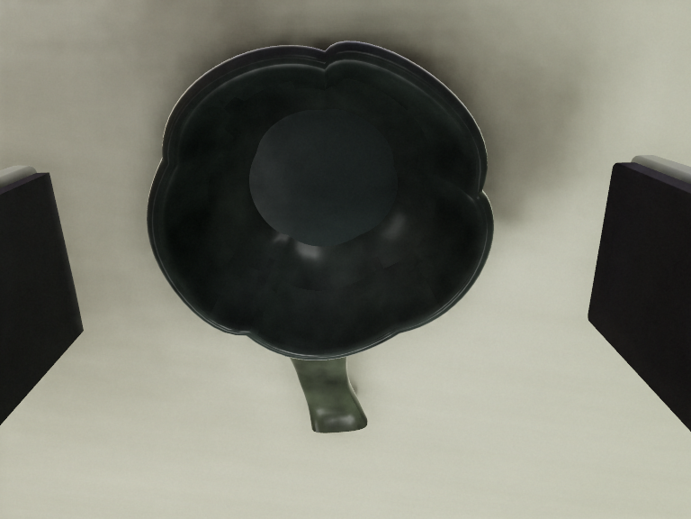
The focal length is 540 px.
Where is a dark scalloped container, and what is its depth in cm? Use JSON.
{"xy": [309, 244], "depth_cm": 12.7}
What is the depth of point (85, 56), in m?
0.108
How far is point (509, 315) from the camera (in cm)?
14.9
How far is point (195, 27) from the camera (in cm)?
10.6
